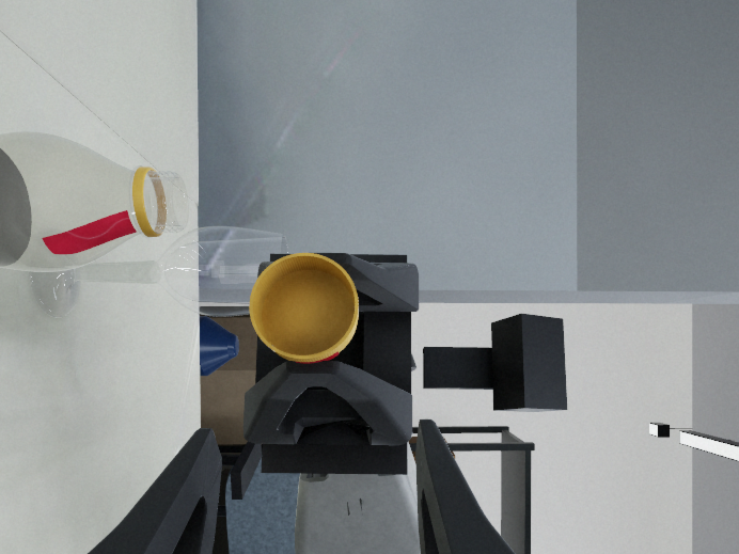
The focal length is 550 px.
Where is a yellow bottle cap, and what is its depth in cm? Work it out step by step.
Location: (314, 307)
Endpoints: (303, 252), (303, 363)
Size in the image = 363 - 252 = 111 px
True size ≈ 3.1 cm
Depth = focal length * true size / size in the image = 550 * 3.1 / 111 = 15.4 cm
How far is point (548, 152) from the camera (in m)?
0.920
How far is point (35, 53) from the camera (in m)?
0.397
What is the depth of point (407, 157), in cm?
89.2
